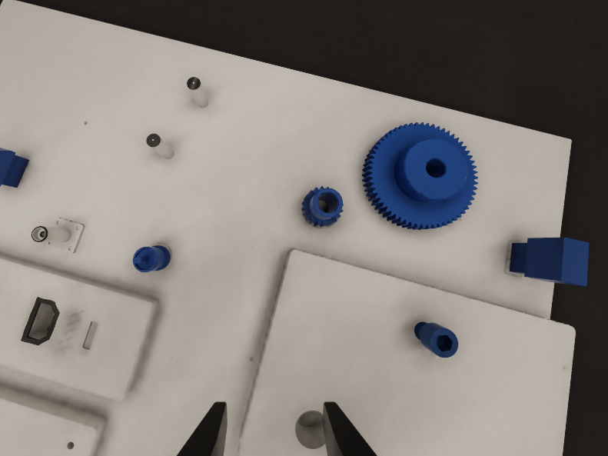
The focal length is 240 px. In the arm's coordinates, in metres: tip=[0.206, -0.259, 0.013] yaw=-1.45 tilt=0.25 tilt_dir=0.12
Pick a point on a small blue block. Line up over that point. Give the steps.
Small blue block: at (4, 166)
Where the gripper would land: (273, 364)
Error right in the picture ~ -0.152 m
Error up in the picture ~ 0.103 m
Picture right, in the arm's axes = (cos(yaw), sin(yaw)) = (cos(-1.45), sin(-1.45)) = (0.121, -0.993)
Picture up, in the arm's axes = (-sin(yaw), cos(yaw)) = (0.993, 0.121)
Move = error right * picture right + error up * picture up = -0.152 * (0.121, -0.993) + 0.103 * (0.993, 0.121) = (0.084, 0.163) m
Goal = tip + move = (0.206, -0.259) + (0.084, 0.163) = (0.290, -0.096) m
Length of the move = sqrt(0.084**2 + 0.163**2) = 0.183 m
Lined up before the move (within 0.02 m)? 0.183 >= 0.02, so no
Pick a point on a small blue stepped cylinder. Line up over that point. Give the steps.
Small blue stepped cylinder: at (147, 256)
Where the gripper would land: (273, 364)
Error right in the picture ~ -0.066 m
Error up in the picture ~ 0.053 m
Picture right, in the arm's axes = (cos(yaw), sin(yaw)) = (cos(-1.45), sin(-1.45)) = (0.121, -0.993)
Picture up, in the arm's axes = (-sin(yaw), cos(yaw)) = (0.993, 0.121)
Move = error right * picture right + error up * picture up = -0.066 * (0.121, -0.993) + 0.053 * (0.993, 0.121) = (0.045, 0.072) m
Goal = tip + move = (0.206, -0.259) + (0.045, 0.072) = (0.251, -0.187) m
Length of the move = sqrt(0.045**2 + 0.072**2) = 0.085 m
Lined up before the move (within 0.02 m)? 0.085 >= 0.02, so no
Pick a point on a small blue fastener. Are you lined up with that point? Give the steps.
Small blue fastener: at (440, 335)
Where the gripper would land: (273, 364)
Error right in the picture ~ 0.079 m
Error up in the picture ~ 0.017 m
Picture right, in the arm's axes = (cos(yaw), sin(yaw)) = (cos(-1.45), sin(-1.45)) = (0.121, -0.993)
Picture up, in the arm's axes = (-sin(yaw), cos(yaw)) = (0.993, 0.121)
Move = error right * picture right + error up * picture up = 0.079 * (0.121, -0.993) + 0.017 * (0.993, 0.121) = (0.026, -0.076) m
Goal = tip + move = (0.206, -0.259) + (0.026, -0.076) = (0.232, -0.335) m
Length of the move = sqrt(0.026**2 + (-0.076)**2) = 0.080 m
Lined up (within 0.02 m)? 0.080 >= 0.02, so no
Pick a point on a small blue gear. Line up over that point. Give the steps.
Small blue gear: at (328, 197)
Where the gripper would land: (273, 364)
Error right in the picture ~ 0.031 m
Error up in the picture ~ 0.085 m
Picture right, in the arm's axes = (cos(yaw), sin(yaw)) = (cos(-1.45), sin(-1.45)) = (0.121, -0.993)
Picture up, in the arm's axes = (-sin(yaw), cos(yaw)) = (0.993, 0.121)
Move = error right * picture right + error up * picture up = 0.031 * (0.121, -0.993) + 0.085 * (0.993, 0.121) = (0.088, -0.020) m
Goal = tip + move = (0.206, -0.259) + (0.088, -0.020) = (0.294, -0.279) m
Length of the move = sqrt(0.088**2 + (-0.020)**2) = 0.090 m
Lined up before the move (within 0.02 m)? 0.090 >= 0.02, so no
